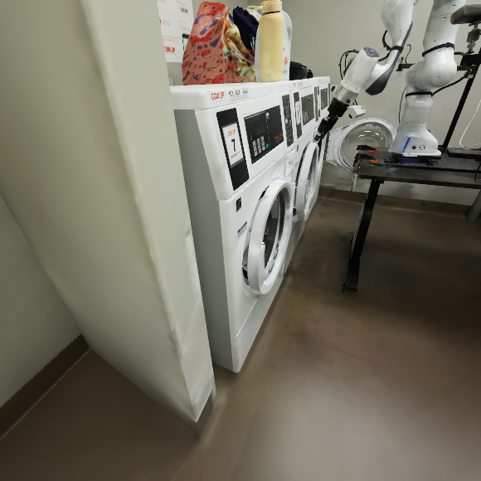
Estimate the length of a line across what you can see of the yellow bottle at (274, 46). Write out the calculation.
Real size ≈ 9.1 cm
Opposite edges: (259, 46), (283, 46)
Apparent size = 283 − 259 = 24 px
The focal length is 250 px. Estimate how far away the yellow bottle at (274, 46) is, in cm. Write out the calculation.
Distance from the camera = focal length × real size ÷ apparent size = 250 × 9.1 ÷ 24 = 94.8 cm
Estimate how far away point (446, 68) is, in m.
0.981
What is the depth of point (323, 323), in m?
1.369
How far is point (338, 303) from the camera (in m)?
1.484
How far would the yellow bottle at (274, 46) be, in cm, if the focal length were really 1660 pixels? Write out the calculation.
Distance from the camera = focal length × real size ÷ apparent size = 1660 × 9.1 ÷ 24 = 629.4 cm
